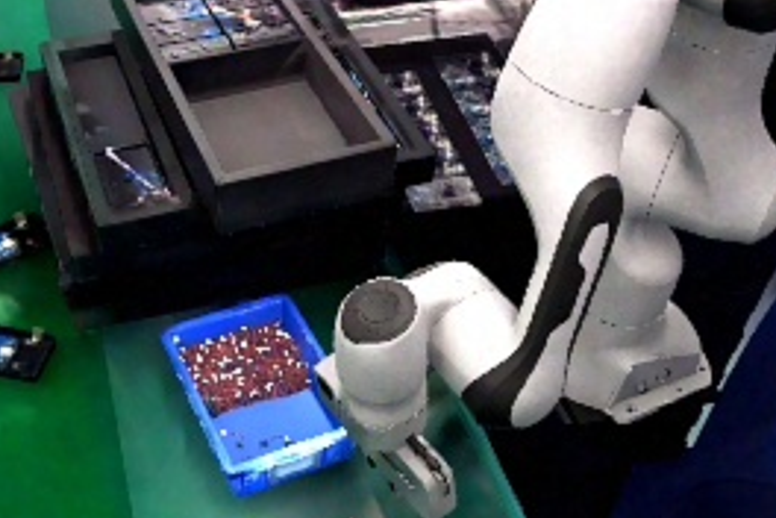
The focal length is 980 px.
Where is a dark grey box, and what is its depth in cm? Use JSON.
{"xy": [245, 104], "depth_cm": 130.9}
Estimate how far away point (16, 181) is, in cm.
157.2
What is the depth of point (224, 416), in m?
1.25
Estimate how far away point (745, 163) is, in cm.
96.5
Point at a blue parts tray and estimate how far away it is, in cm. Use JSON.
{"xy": [263, 469], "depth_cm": 112.5}
